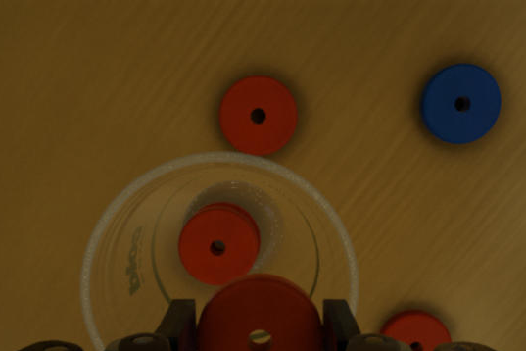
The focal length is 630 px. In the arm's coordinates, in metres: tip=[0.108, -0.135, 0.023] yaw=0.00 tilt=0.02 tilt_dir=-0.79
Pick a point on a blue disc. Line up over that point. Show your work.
Blue disc: pixel (458, 77)
Spot straight below the gripper: (257, 246)
Offset right in the image: about 0.095 m
Offset up in the image: about 0.080 m
Image right, in the arm's axes = (cos(yaw), sin(yaw)) = (cos(0.00), sin(0.00)) = (1.000, 0.000)
Image up, in the arm's axes = (-sin(yaw), cos(yaw)) = (0.000, 1.000)
Move = offset right * image right + offset up * image up = 0.095 * (1.000, 0.000) + 0.080 * (0.000, 1.000) = (0.095, 0.080) m
New position = tip + move = (0.108, -0.135) + (0.095, 0.080) = (0.203, -0.055) m
Distance to move = sqrt(0.095^2 + 0.080^2) = 0.124 m
Lined up before the move (within 0.02 m)? 0.124 >= 0.02, so no
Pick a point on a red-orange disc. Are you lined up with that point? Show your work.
Red-orange disc: pixel (245, 90)
Spot straight below the gripper: (257, 246)
Offset right in the image: about -0.006 m
Offset up in the image: about 0.075 m
Image right, in the arm's axes = (cos(yaw), sin(yaw)) = (cos(0.00), sin(0.00)) = (1.000, 0.000)
Image up, in the arm's axes = (-sin(yaw), cos(yaw)) = (0.000, 1.000)
Move = offset right * image right + offset up * image up = -0.006 * (1.000, 0.000) + 0.075 * (0.000, 1.000) = (-0.006, 0.075) m
New position = tip + move = (0.108, -0.135) + (-0.006, 0.075) = (0.102, -0.060) m
Distance to move = sqrt((-0.006)^2 + 0.075^2) = 0.075 m
Lined up (within 0.02 m)? 0.075 >= 0.02, so no
